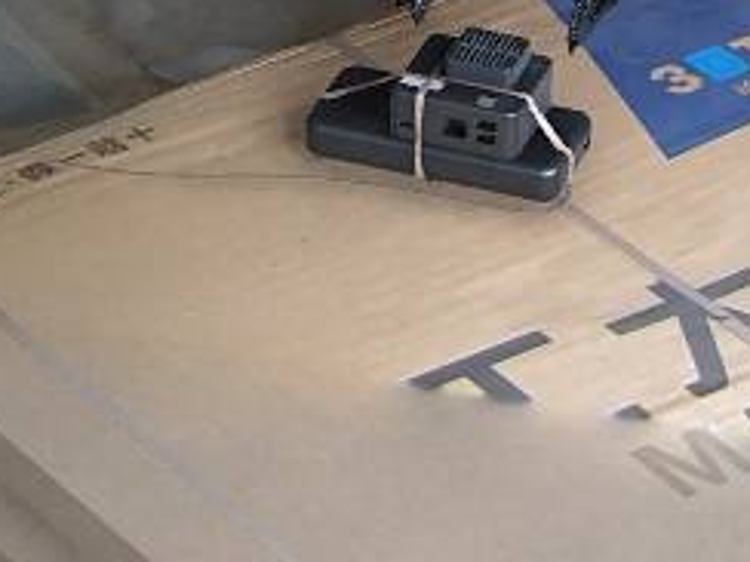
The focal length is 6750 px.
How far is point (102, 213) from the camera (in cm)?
386.9
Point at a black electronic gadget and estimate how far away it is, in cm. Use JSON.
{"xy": [453, 112], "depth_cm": 389.2}
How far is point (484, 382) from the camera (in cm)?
375.5
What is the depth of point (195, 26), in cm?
426.3
